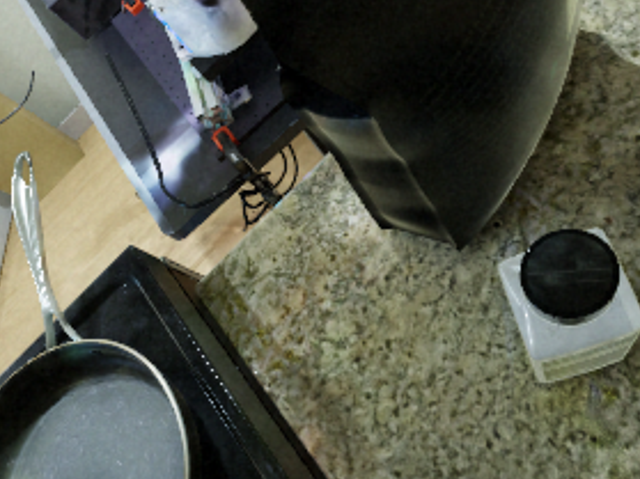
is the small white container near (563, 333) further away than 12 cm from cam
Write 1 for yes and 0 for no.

1

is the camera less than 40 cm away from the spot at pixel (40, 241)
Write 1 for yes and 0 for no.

0

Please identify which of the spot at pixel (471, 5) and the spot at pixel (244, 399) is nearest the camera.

spot at pixel (471, 5)

